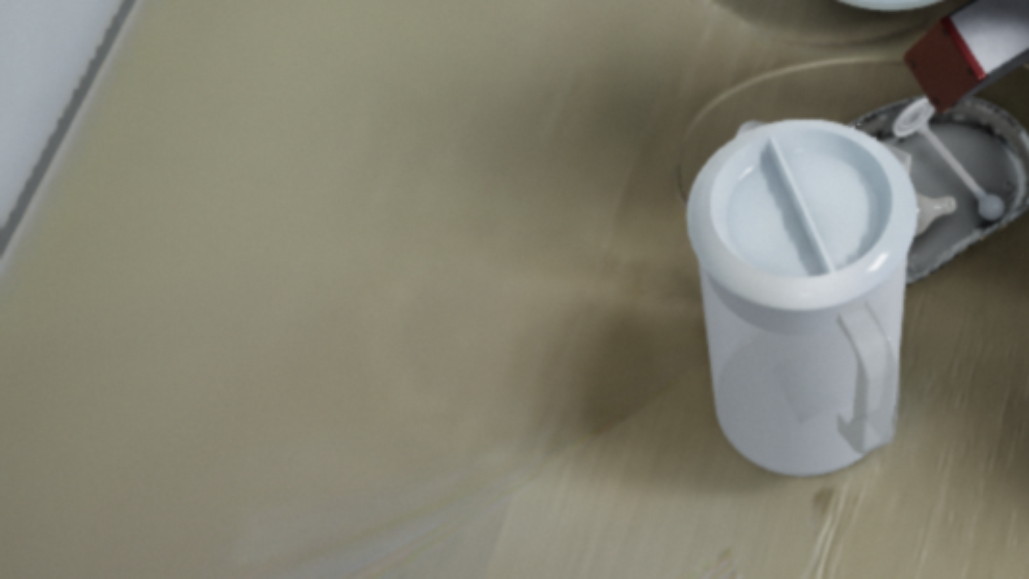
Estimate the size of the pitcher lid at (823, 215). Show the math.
Physical span ≈ 13.4 cm
Opposite edges: (687, 215), (917, 215)
Span in pixels = 917 - 687 = 230 px
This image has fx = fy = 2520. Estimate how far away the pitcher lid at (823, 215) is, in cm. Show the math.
Distance = focal length * physical span / span in pixels = 2520 * 13.4 / 230 = 146.8 cm
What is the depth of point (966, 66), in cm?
147.7
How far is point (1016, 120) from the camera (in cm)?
174.9
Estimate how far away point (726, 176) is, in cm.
149.4
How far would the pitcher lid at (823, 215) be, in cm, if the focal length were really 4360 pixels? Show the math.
Distance = focal length * physical span / span in pixels = 4360 * 13.4 / 230 = 254.0 cm
